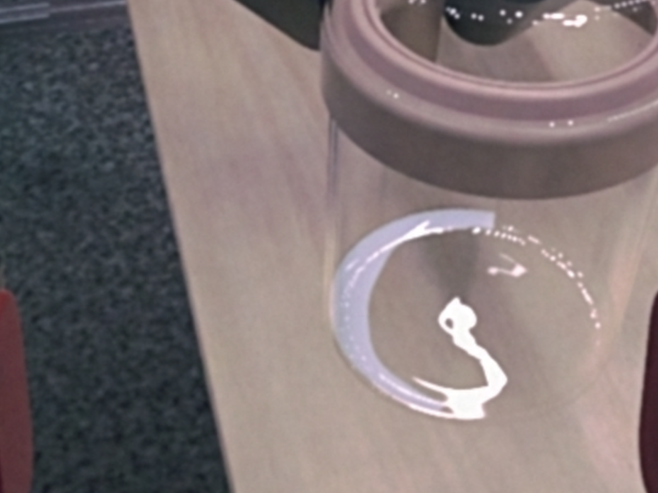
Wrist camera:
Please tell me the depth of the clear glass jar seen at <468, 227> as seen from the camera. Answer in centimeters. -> 21.4 centimeters
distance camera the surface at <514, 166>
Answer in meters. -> 0.200 meters
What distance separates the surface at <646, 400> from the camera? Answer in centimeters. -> 17.2 centimeters
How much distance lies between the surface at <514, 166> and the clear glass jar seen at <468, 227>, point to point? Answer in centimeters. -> 1.9 centimeters
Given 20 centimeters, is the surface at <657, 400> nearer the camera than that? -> Yes
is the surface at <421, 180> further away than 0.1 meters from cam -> Yes
